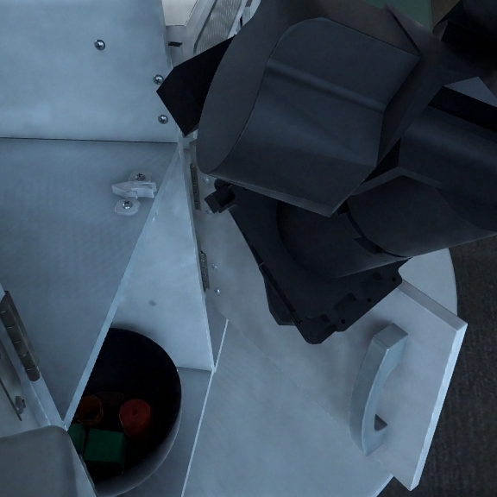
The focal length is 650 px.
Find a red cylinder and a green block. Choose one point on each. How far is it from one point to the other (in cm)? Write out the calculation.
Red cylinder: at (136, 418), depth ≈ 60.1 cm
Green block: at (96, 456), depth ≈ 58.7 cm
Gap in the image plane ≈ 4.8 cm
Depth gap = 60.1 - 58.7 = 1.4 cm
Straight-line distance = sqrt(gap in the image plane^2 + depth gap^2) = sqrt(4.8^2 + 1.4^2) = 5.0 cm
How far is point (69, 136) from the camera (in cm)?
49.9
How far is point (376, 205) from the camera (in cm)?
24.9
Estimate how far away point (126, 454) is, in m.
0.607
